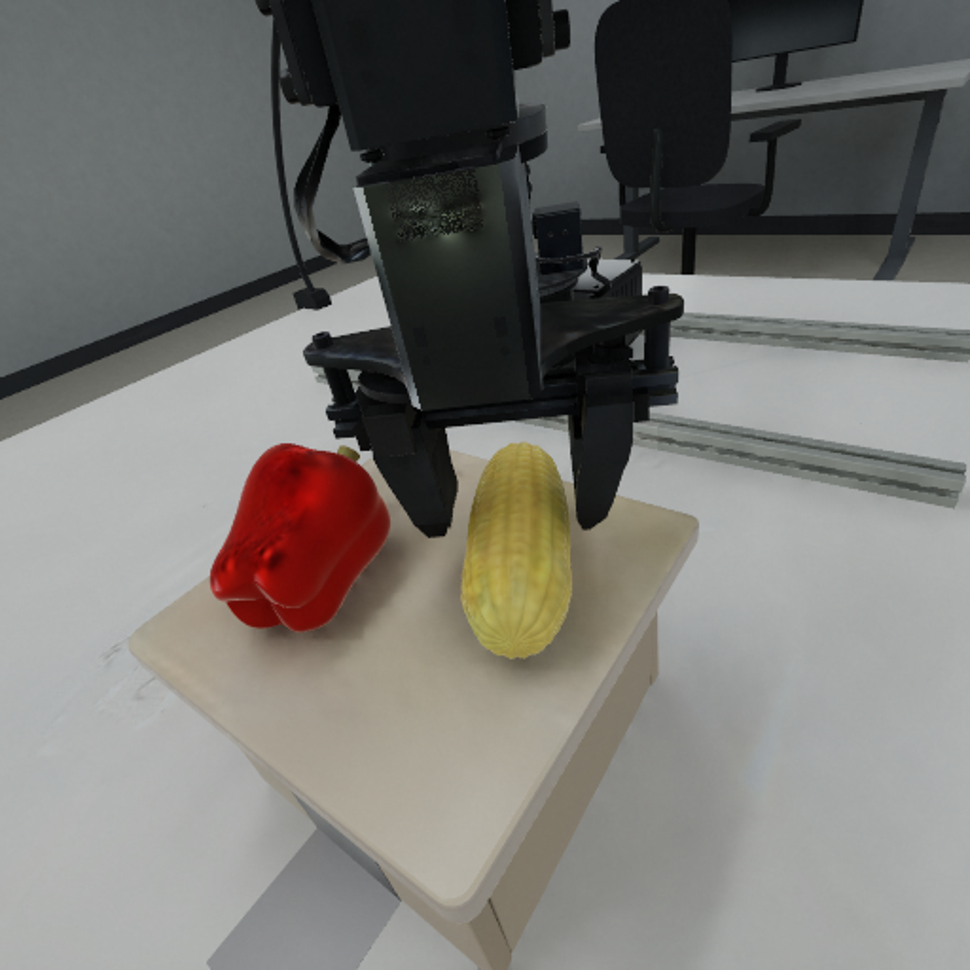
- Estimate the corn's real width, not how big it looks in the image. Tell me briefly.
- It's about 3.2 cm across.
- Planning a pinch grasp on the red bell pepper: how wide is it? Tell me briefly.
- About 4.7 cm.
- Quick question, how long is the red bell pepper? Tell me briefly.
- Roughly 7.5 cm.
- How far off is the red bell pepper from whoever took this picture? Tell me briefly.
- It's roughly 17.1 cm from the lens.
